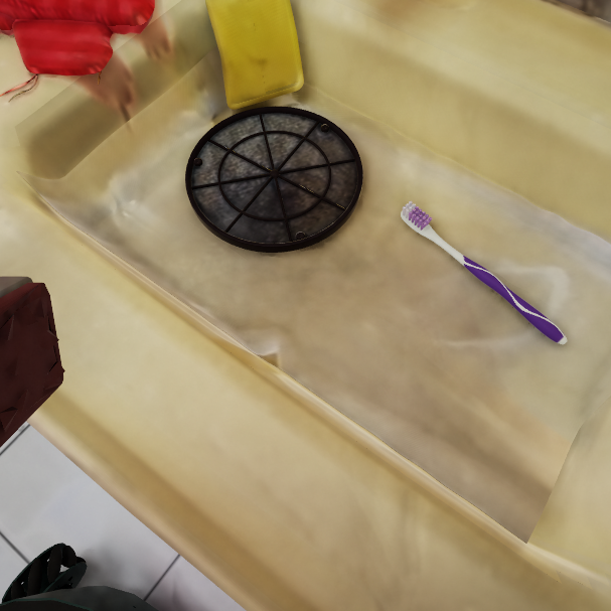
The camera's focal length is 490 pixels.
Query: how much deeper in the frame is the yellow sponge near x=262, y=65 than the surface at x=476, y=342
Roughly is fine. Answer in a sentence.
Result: The depth gap between the surface at x=476, y=342 and the farther yellow sponge near x=262, y=65 is 3 inches.
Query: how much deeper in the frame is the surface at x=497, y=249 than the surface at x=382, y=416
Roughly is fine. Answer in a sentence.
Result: The depth gap between the surface at x=382, y=416 and the farther surface at x=497, y=249 is 5 inches.
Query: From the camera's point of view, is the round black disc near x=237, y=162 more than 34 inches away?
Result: nope
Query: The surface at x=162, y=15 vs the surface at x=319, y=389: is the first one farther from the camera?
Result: yep
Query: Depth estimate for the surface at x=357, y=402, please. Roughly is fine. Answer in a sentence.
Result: Seen from the camera, the surface at x=357, y=402 lies at a depth of 14 inches.
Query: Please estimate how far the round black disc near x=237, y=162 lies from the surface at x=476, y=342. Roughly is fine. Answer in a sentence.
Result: Between the round black disc near x=237, y=162 and the surface at x=476, y=342, the distance is 11 inches.
